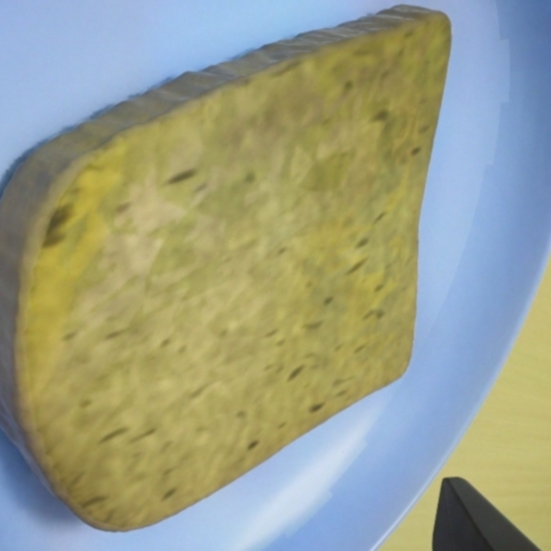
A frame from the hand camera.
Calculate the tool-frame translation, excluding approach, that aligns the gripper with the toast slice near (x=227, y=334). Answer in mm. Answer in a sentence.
The in-plane displacement from the gripper axis to the toast slice near (x=227, y=334) amounts to 4 millimeters right and 16 millimeters down.
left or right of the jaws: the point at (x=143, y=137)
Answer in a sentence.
To center on the point at (x=143, y=137), the arm must translate left.
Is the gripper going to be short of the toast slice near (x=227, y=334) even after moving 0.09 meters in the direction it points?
nope
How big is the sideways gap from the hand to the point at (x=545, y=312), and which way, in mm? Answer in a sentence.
Compared with the fingertips, the point at (x=545, y=312) sits off to the side by 132 millimeters right.
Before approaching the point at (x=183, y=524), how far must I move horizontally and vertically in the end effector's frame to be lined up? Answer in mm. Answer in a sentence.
The in-plane displacement from the gripper axis to the point at (x=183, y=524) amounts to 8 millimeters left and 81 millimeters down.
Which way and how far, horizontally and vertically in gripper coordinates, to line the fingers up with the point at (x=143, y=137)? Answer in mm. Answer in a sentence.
In the gripper's frame, pointing the fingers straight at the point at (x=143, y=137) calls for a shift of 10 millimeters left and 36 millimeters up.
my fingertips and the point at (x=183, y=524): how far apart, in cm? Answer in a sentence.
Distance from the claw tips to the point at (x=183, y=524) is estimated at 10.8 centimeters.
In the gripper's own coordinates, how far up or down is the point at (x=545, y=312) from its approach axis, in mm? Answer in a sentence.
The up/down move of the end effector in its own frame that lines it up with the point at (x=545, y=312) is 102 millimeters down.
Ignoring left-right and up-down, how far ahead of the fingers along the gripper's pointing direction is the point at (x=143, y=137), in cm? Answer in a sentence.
Projected onto the approach axis, the distance from the fingertips to the point at (x=143, y=137) comes to 5.2 centimeters.
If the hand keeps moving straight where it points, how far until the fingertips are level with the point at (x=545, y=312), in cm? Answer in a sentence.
To be level with the point at (x=545, y=312), the gripper must still advance 20.3 centimeters.
